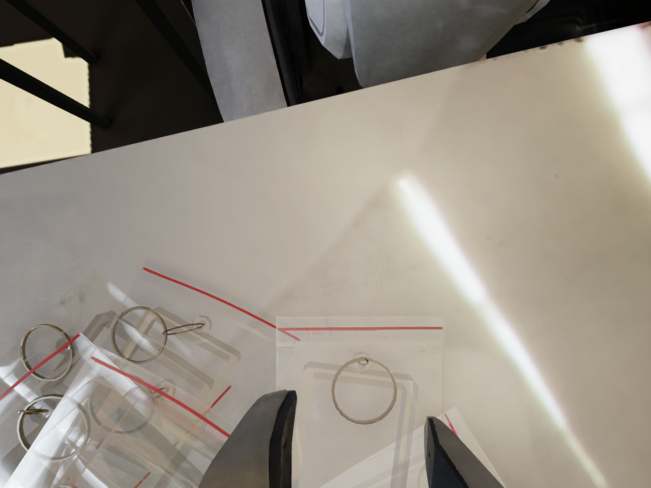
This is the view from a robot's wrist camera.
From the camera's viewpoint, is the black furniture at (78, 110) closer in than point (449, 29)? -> no
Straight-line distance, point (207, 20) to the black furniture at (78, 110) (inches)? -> 20.7 inches
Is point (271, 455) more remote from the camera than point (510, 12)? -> no
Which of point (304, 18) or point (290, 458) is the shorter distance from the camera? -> point (290, 458)
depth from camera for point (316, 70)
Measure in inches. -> 22.7 inches
